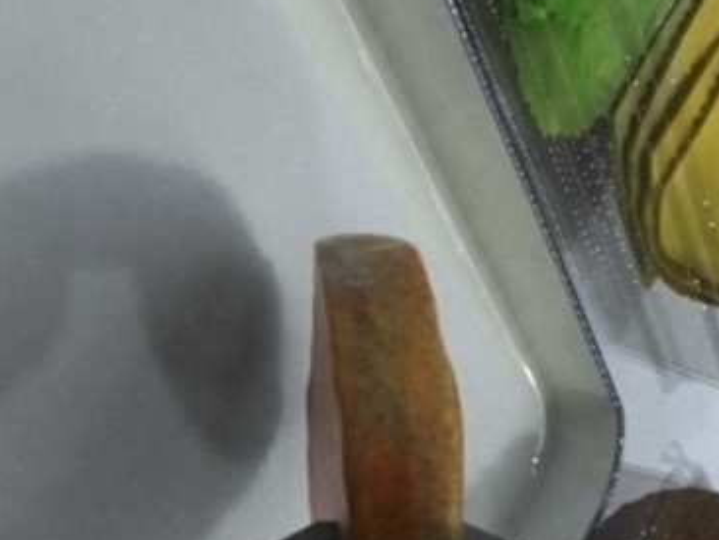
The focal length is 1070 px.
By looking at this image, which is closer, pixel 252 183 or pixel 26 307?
pixel 26 307

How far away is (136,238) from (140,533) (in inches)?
2.69

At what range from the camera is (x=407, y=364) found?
174 mm

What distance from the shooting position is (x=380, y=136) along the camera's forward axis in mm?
279

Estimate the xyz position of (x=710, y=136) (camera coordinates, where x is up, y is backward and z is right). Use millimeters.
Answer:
(43, -342, 112)

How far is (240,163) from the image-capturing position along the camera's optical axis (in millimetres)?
242

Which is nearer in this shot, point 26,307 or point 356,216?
point 26,307

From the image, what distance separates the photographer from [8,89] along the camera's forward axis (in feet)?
0.63

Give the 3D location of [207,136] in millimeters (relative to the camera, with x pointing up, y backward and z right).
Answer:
(29, -232, -33)

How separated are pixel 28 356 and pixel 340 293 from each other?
0.215ft

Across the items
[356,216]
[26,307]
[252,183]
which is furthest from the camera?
[356,216]

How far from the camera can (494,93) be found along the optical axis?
0.27 m

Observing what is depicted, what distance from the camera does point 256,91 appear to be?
24.0 cm

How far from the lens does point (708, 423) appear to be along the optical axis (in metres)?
0.52

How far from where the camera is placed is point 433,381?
173 millimetres

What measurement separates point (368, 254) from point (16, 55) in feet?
0.24

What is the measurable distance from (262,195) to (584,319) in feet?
0.42
